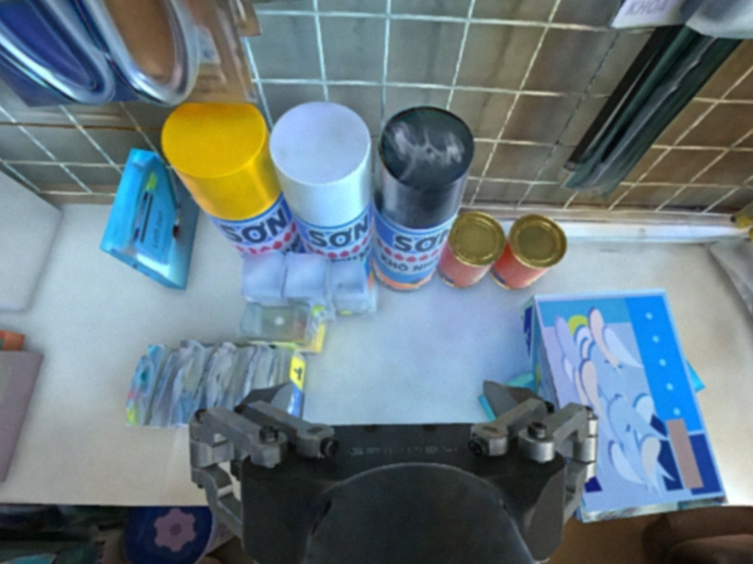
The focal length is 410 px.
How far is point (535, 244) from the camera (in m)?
0.384
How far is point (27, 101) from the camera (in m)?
0.231
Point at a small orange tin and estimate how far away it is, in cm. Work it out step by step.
Pixel: (530, 249)
Opposite edges: (496, 283), (556, 222)
Span in the image = sqrt((556 - 496)^2 + (283 - 222)^2) = 86 px
True span: about 8.7 cm
Distance = focal length * true span / span in the image = 410 * 8.7 / 86 = 41.5 cm
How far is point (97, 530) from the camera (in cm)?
49.2
